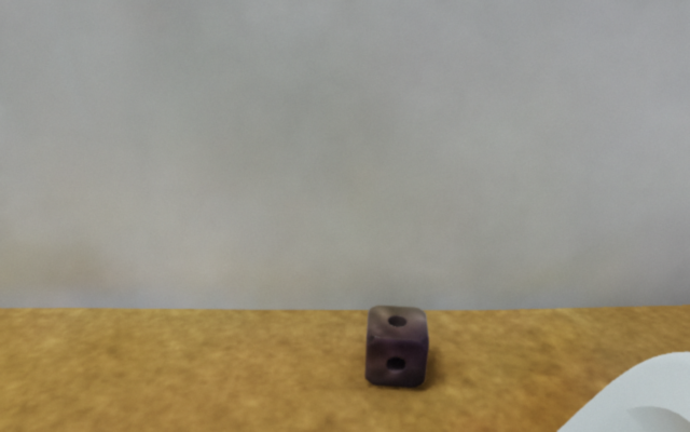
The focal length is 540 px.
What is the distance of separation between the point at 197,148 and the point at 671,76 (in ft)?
0.939

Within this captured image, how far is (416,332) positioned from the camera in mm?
307

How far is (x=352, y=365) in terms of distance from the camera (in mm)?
334

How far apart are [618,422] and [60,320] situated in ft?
1.220

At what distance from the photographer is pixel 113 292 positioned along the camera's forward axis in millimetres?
378

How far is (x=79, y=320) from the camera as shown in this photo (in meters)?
0.371

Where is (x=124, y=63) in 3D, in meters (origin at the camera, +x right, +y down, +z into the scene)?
(-0.124, -0.086, 0.303)

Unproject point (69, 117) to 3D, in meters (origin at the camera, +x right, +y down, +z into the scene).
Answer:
(-0.163, -0.058, 0.317)

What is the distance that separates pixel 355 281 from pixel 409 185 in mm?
81

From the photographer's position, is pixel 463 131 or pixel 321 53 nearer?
pixel 321 53

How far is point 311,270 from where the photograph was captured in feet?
1.220

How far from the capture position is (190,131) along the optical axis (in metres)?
0.324

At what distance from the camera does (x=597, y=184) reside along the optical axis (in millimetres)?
348

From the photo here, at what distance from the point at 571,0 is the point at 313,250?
0.705ft

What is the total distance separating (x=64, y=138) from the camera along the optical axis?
323 millimetres

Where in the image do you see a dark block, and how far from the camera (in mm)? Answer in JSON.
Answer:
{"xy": [389, 334], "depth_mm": 304}

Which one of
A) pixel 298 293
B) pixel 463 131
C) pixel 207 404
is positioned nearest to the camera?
pixel 207 404

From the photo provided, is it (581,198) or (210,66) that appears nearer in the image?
(210,66)
